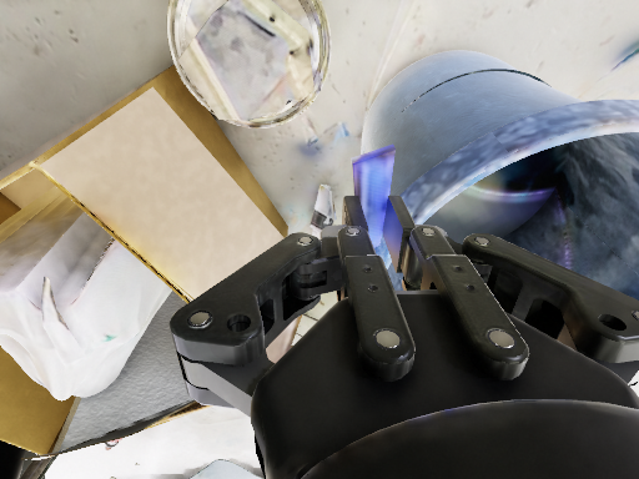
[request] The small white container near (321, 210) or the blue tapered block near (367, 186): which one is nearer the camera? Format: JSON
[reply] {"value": "blue tapered block"}
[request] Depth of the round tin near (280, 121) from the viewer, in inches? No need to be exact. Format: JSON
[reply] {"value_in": 15}
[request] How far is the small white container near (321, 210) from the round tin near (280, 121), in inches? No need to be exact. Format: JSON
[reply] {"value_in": 7}
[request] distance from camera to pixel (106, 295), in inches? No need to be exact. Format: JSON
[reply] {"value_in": 11}
